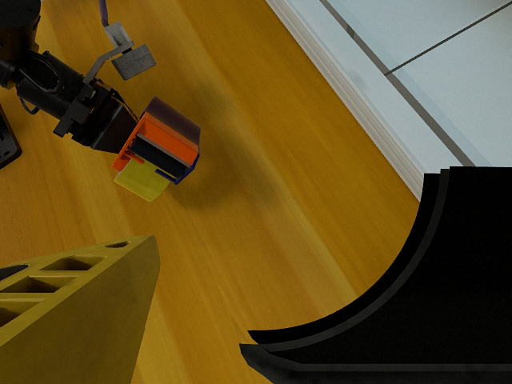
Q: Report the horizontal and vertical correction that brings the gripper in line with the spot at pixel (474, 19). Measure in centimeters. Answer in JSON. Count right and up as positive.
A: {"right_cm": 19.5, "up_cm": 6.9}
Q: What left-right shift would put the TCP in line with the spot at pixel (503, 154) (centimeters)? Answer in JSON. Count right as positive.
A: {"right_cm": 19.2}
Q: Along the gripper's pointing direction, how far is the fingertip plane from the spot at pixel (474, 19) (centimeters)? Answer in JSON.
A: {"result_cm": 24.3}
